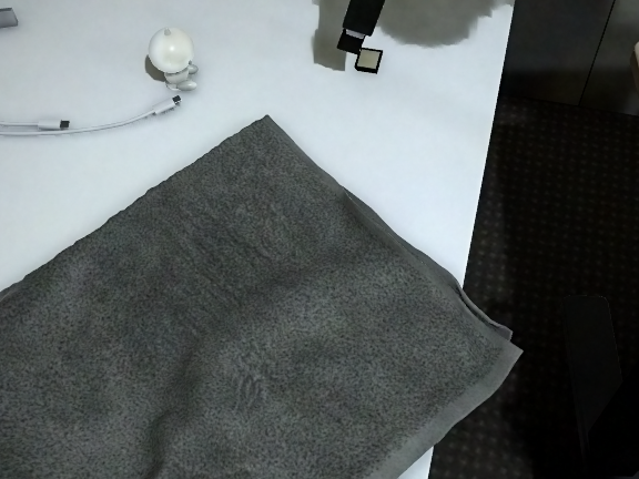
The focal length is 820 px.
The estimated depth of the white cable at column 159, row 105 from the camera is seventy-eight centimetres.
Pixel column 500, row 327 has a depth from the camera of sixty-five centimetres.
Of the two, pixel column 321, row 452 and pixel column 12, row 3, the one nearest the camera is pixel column 321, row 452.
The depth gap between pixel column 323, row 165 and the farther pixel column 526, row 450 is seventy-nine centimetres.
Between pixel column 596, row 119 and pixel column 72, row 84, the greater distance from the camera belongs to pixel column 596, row 119.
